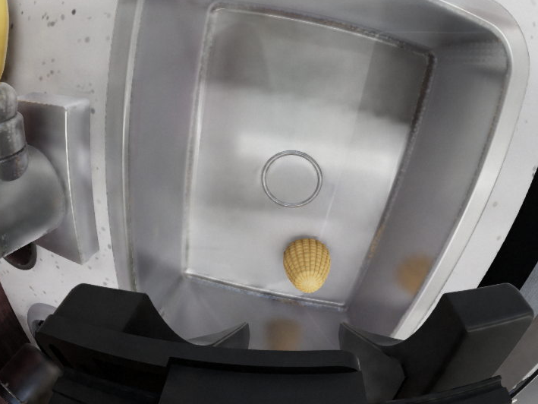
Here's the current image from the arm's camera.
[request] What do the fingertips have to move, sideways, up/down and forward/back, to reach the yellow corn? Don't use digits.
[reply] Seven millimetres to the right, eight millimetres up, thirty-eight millimetres forward.
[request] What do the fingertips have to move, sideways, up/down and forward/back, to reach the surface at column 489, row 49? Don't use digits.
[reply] Eighty-six millimetres to the right, one hundred forty-eight millimetres up, fourteen millimetres forward.
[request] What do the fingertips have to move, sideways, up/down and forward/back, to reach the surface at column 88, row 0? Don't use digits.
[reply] Ninety-five millimetres to the left, one hundred seventy-two millimetres up, thirteen millimetres forward.
